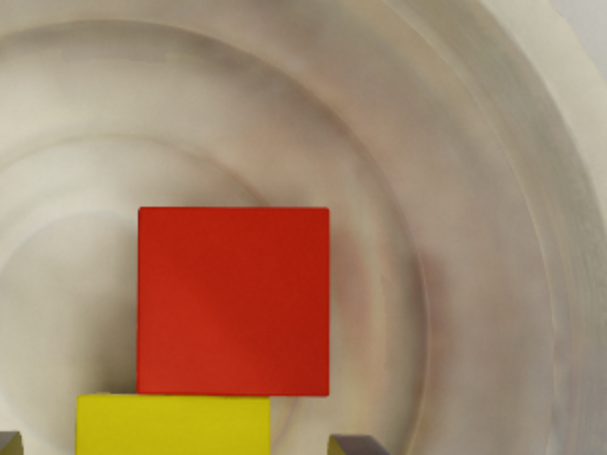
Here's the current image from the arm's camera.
<question>Need to know the nearer one: the spot at pixel column 292, row 367 or the spot at pixel column 274, row 194.
A) the spot at pixel column 274, row 194
B) the spot at pixel column 292, row 367</question>
<answer>B) the spot at pixel column 292, row 367</answer>
<question>What is the Euclidean distance between the red block @ column 203, row 292 and the spot at pixel column 292, row 367?</question>
<answer>18 millimeters</answer>
<question>How far from the camera would you say the red block @ column 203, row 292 is?
A) 144 millimeters
B) 97 millimeters
C) 317 millimeters
D) 214 millimeters</question>
<answer>A) 144 millimeters</answer>
<question>How far back from the lens is the spot at pixel column 217, row 18?
A) 73 millimeters
B) 157 millimeters
C) 34 millimeters
D) 340 millimeters</question>
<answer>B) 157 millimeters</answer>
